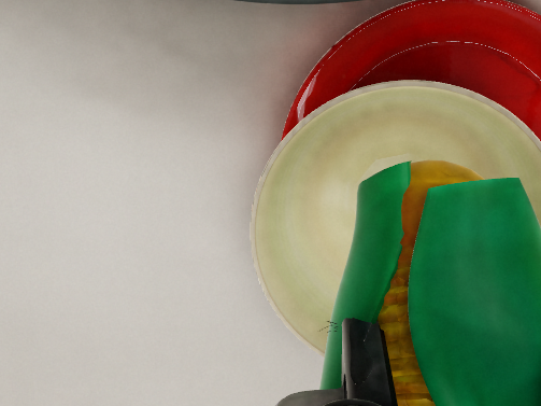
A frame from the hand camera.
Q1. For this image, is the camera closer to the point at (32, 65) or not, when compared with the point at (475, 298)? Answer yes or no.
A1. No.

Q2. How far is the point at (250, 13) from me, looking through this camera? (in centimetres) A rough figure will do.
A2. 25

Q3. Compute the depth of the point at (328, 26) in camera coordinates. (in centimetres) A rough figure will do.
A3. 25

Q4. Quick one: depth of the point at (199, 44)? (in centimetres) A rough figure will do.
A4. 25

Q5. What's the camera's distance to the point at (467, 97)? (in centimetres) A rough figure will do.
A5. 21

Q6. Depth reading at the point at (28, 91)? (in centimetres) A rough figure will do.
A6. 26

